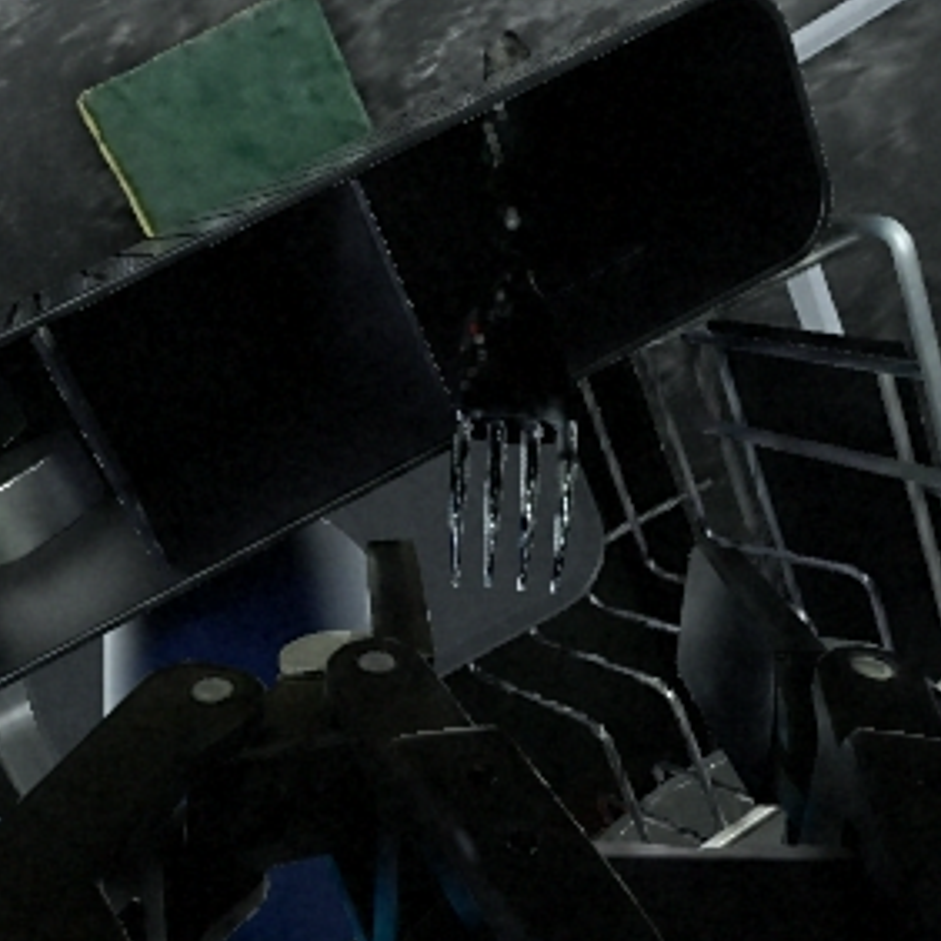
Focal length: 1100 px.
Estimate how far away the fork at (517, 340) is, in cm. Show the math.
Actual span ≈ 2.2 cm
Endpoints: (461, 340), (563, 340)
Apparent span = 563 - 461 = 102 px
Distance from the camera = focal length × actual span / apparent span = 1100 × 2.2 / 102 = 23.7 cm
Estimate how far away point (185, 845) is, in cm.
12.5
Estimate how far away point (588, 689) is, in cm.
43.1
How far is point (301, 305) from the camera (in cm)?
30.7
